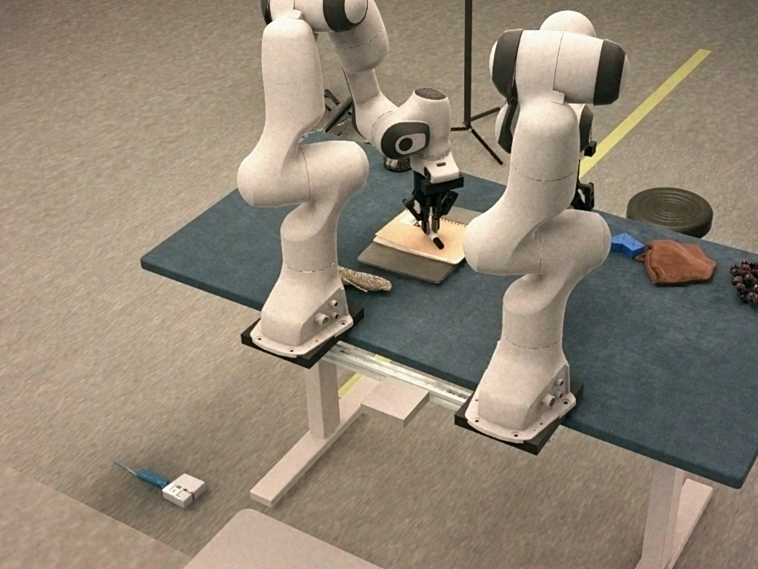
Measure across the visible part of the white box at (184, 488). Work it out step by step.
Physical span ~ 8.8 cm
Edges: (171, 501), (196, 478)
Span in the image = sqrt((196 - 171)**2 + (501 - 478)**2) = 34 px
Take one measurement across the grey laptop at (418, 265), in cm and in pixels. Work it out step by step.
Physical span ~ 21.9 cm
Edges: (359, 256), (453, 271)
Span in the image = sqrt((453 - 359)**2 + (271 - 256)**2) = 95 px
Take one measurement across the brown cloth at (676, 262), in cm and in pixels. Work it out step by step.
Physical span ~ 15.9 cm
Edges: (643, 262), (716, 262)
Span in the image = 716 - 643 = 73 px
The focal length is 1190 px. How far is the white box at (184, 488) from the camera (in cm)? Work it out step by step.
Distance = focal length * physical span / span in the image = 1190 * 8.8 / 34 = 308.0 cm
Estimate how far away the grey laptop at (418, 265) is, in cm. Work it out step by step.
Distance = focal length * physical span / span in the image = 1190 * 21.9 / 95 = 274.3 cm
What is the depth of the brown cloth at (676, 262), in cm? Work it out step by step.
Distance = focal length * physical span / span in the image = 1190 * 15.9 / 73 = 259.2 cm
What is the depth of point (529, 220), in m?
1.962
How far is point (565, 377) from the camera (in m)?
2.207
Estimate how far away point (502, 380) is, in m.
2.156
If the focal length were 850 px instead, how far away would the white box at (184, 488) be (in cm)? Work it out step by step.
Distance = focal length * physical span / span in the image = 850 * 8.8 / 34 = 220.0 cm
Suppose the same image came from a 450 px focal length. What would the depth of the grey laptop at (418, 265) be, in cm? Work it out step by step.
Distance = focal length * physical span / span in the image = 450 * 21.9 / 95 = 103.7 cm
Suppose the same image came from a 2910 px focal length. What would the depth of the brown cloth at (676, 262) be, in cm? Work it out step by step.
Distance = focal length * physical span / span in the image = 2910 * 15.9 / 73 = 633.8 cm
